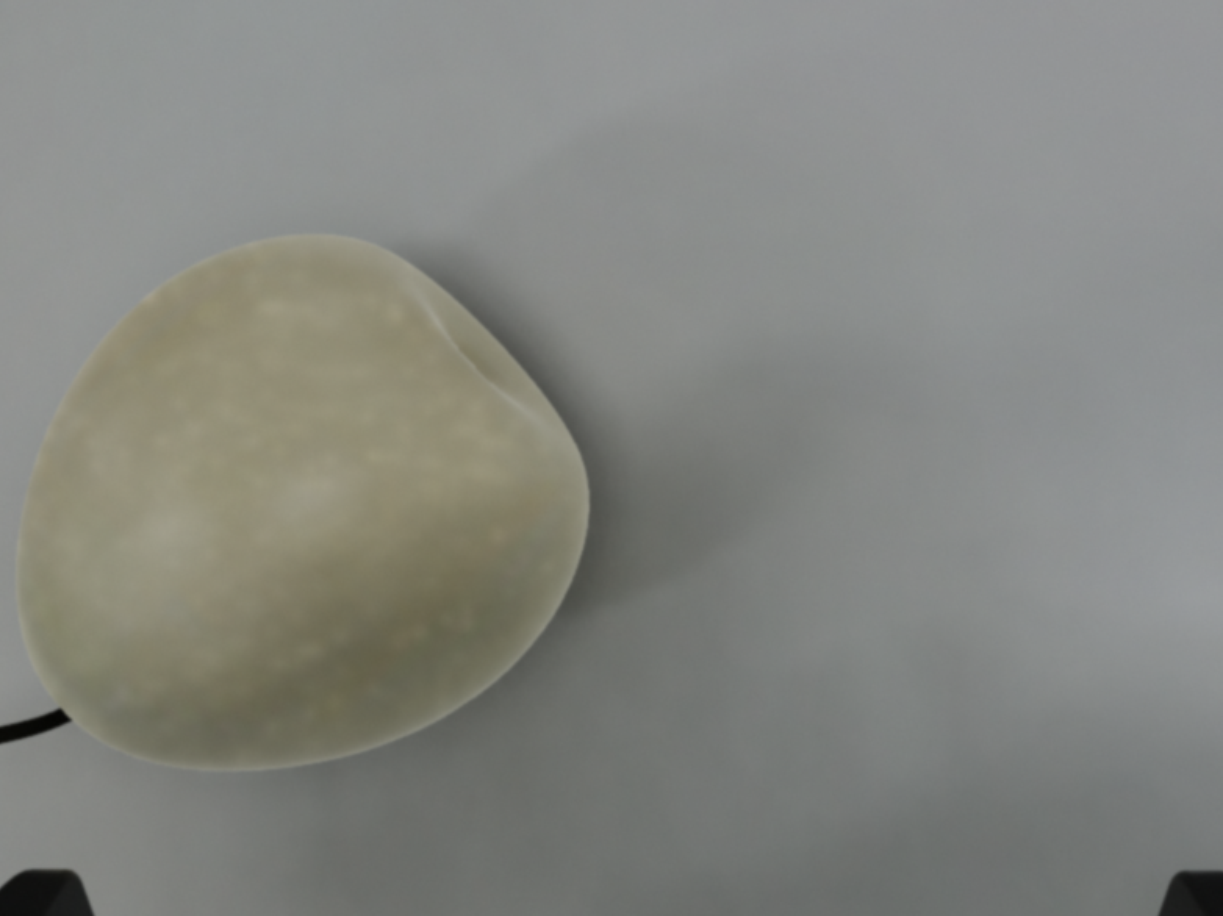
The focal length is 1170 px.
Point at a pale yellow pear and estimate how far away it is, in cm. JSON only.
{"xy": [258, 483], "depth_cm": 13.8}
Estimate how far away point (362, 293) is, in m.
0.151
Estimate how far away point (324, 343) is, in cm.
14.4
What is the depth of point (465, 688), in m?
0.161
